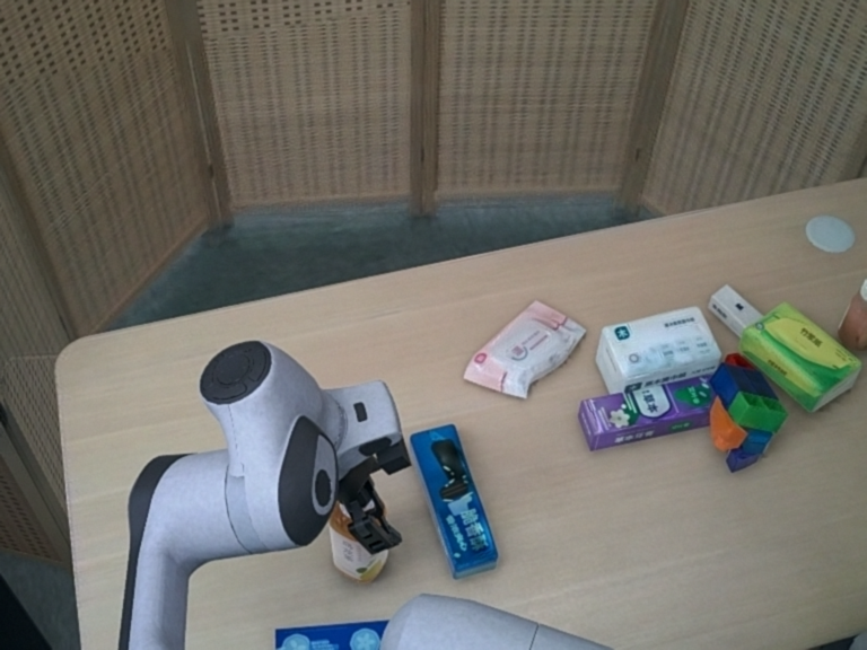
Side to side, the width of the white tissue pack at (x=690, y=347) is about 0.1 m.
Physically, the blue small box at (x=472, y=541) is about 0.2 m in length.
Relative to the camera, the pink wet wipes pack at (x=506, y=362) sits at a depth of 1.6 m.
A gripper closing on the pink wet wipes pack at (x=506, y=362) needs an opening of about 0.1 m.
Between the pink wet wipes pack at (x=506, y=362) and the blue small box at (x=472, y=541), the distance is 0.3 m.
